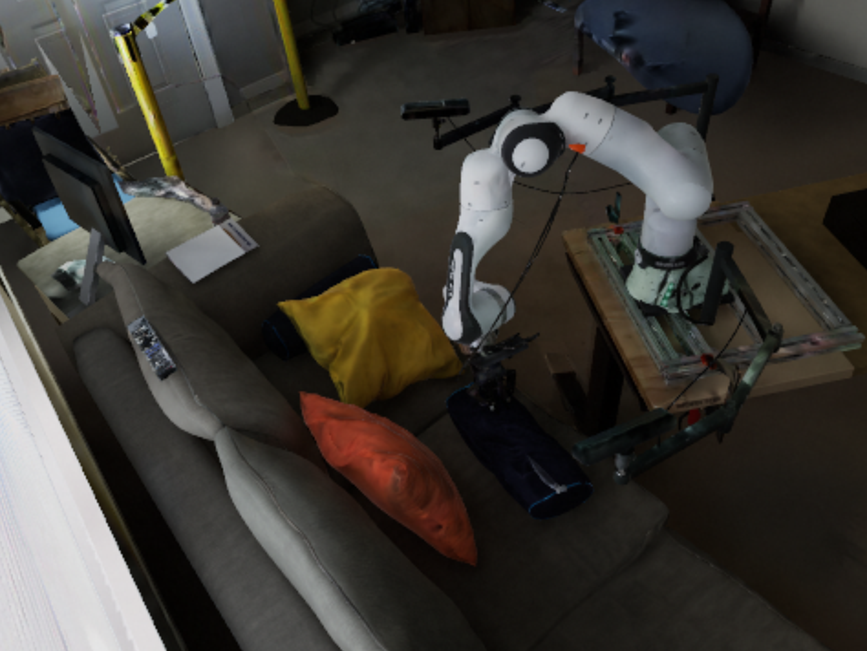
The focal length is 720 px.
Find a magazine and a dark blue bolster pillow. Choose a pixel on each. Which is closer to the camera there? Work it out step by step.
Magazine: pixel (185, 255), depth ≈ 214.5 cm
Dark blue bolster pillow: pixel (544, 480), depth ≈ 162.6 cm
Compare the depths: 162.6 < 214.5
Closer: dark blue bolster pillow
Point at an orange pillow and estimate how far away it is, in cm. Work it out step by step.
Location: (434, 501)
Opposite edges: (300, 394), (473, 533)
Apparent span = √((473 − 300)² + (533 − 394)²) = 222 px
Actual span ≈ 50.1 cm
Distance = focal length × actual span ÷ apparent span = 720 × 50.1 ÷ 222 = 162.5 cm
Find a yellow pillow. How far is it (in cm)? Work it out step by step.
Location: (352, 341)
Opposite edges: (314, 358), (431, 315)
Apparent span = √((431 − 314)² + (358 − 315)²) = 125 px
Actual span ≈ 35.6 cm
Distance = focal length × actual span ÷ apparent span = 720 × 35.6 ÷ 125 = 205.1 cm
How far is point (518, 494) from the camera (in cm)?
165.6
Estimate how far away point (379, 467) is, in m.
1.457
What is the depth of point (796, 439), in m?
2.335
